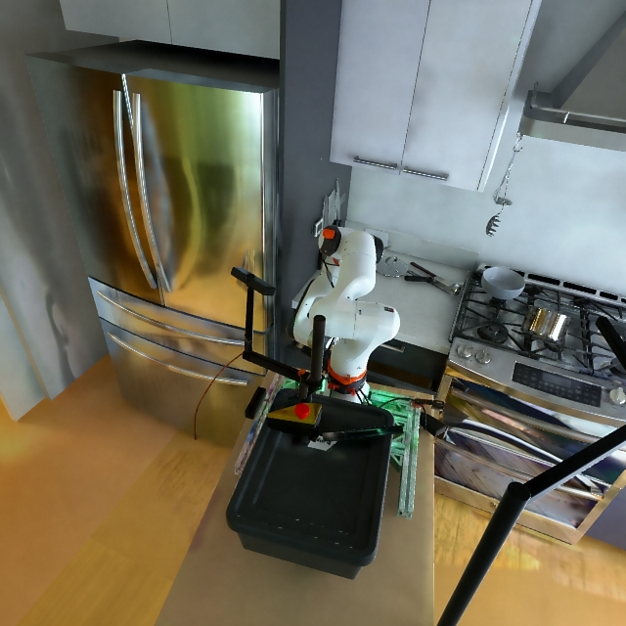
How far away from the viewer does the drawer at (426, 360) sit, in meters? 1.88 meters
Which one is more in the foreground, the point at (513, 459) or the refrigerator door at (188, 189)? the refrigerator door at (188, 189)
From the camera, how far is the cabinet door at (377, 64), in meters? 1.64 meters
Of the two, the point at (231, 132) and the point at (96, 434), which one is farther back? the point at (96, 434)
